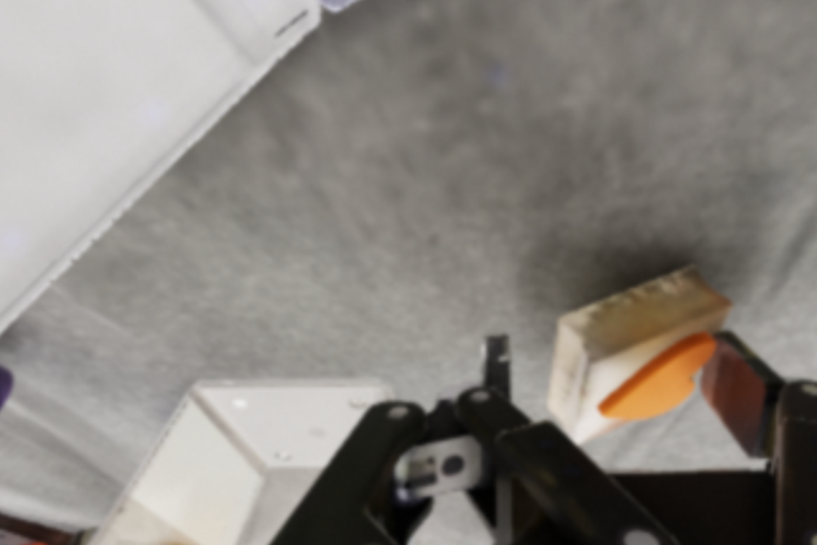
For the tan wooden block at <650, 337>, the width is 5.7 cm.
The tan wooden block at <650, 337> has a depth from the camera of 14.3 cm.
